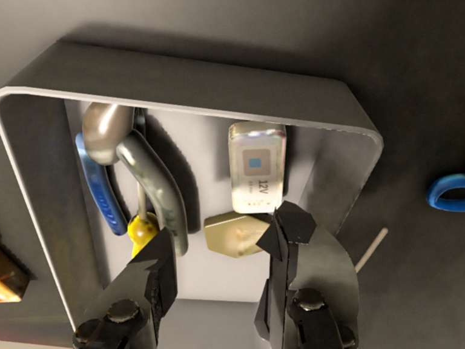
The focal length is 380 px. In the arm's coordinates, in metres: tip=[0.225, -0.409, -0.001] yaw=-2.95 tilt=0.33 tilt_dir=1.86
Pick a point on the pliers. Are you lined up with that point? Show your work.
Pliers: pixel (109, 145)
Where the gripper would land: (223, 166)
Error right in the picture: about -0.044 m
Error up in the picture: about 0.032 m
Picture right, in the arm's axes = (cos(yaw), sin(yaw)) = (cos(-2.95), sin(-2.95)) = (-0.982, -0.190)
Picture up, in the arm's axes = (-sin(yaw), cos(yaw)) = (0.190, -0.982)
Move = error right * picture right + error up * picture up = -0.044 * (-0.982, -0.190) + 0.032 * (0.190, -0.982) = (0.049, -0.023) m
Target = tip + move = (0.225, -0.409) + (0.049, -0.023) = (0.274, -0.432) m
Length of the move = sqrt(0.049^2 + (-0.023)^2) = 0.054 m
Lined up (within 0.02 m)? 0.054 >= 0.02, so no
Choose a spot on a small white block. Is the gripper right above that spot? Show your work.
Small white block: pixel (258, 191)
Where the gripper would land: (223, 166)
Error right in the picture: about 0.017 m
Error up in the picture: about -0.005 m
Picture right, in the arm's axes = (cos(yaw), sin(yaw)) = (cos(-2.95), sin(-2.95)) = (-0.982, -0.190)
Picture up, in the arm's axes = (-sin(yaw), cos(yaw)) = (0.190, -0.982)
Move = error right * picture right + error up * picture up = 0.017 * (-0.982, -0.190) + (-0.005) * (0.190, -0.982) = (-0.018, 0.002) m
Target = tip + move = (0.225, -0.409) + (-0.018, 0.002) = (0.207, -0.407) m
Length of the move = sqrt((-0.018)^2 + 0.002^2) = 0.018 m
Lined up (within 0.02 m)? 0.018 < 0.02, so yes
